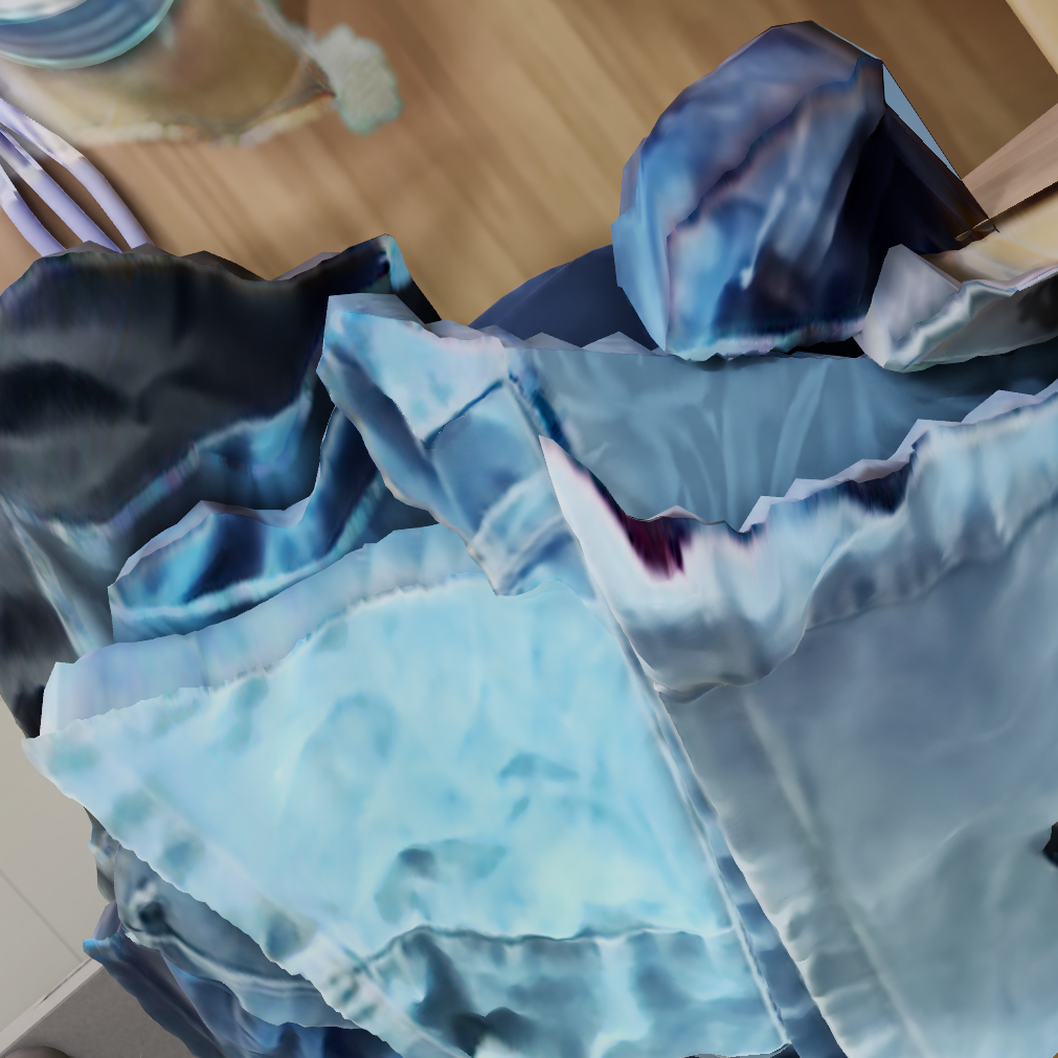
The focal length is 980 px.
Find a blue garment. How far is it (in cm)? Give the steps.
Pixel: (770, 177)
Opposite edges: (629, 306), (915, 109)
Apparent span = √((915 − 629)² + (306 − 109)²) = 347 px
True span ≈ 7.0 cm
Distance from the camera = focal length × true span ÷ apparent span = 980 × 7.0 ÷ 347 = 19.8 cm
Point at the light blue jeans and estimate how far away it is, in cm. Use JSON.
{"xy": [877, 513], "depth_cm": 17.7}
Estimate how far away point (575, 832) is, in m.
0.253
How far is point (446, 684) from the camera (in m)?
0.255
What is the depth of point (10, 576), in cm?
33.3
